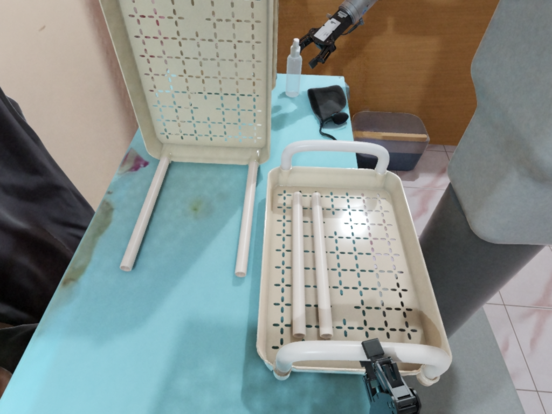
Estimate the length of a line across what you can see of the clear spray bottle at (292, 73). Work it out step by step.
Real size ≈ 10.5 cm
Edge pixels: (291, 97), (294, 57)
Apparent size = √((294 − 291)² + (97 − 57)²) = 40 px
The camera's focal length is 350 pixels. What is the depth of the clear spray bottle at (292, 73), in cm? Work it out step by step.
Distance from the camera = focal length × real size / apparent size = 350 × 10.5 / 40 = 91.9 cm
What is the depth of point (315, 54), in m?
1.67
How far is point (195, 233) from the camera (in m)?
0.64
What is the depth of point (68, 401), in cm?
45.7
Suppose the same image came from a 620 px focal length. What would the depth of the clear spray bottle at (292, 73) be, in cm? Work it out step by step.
Distance from the camera = focal length × real size / apparent size = 620 × 10.5 / 40 = 162.8 cm
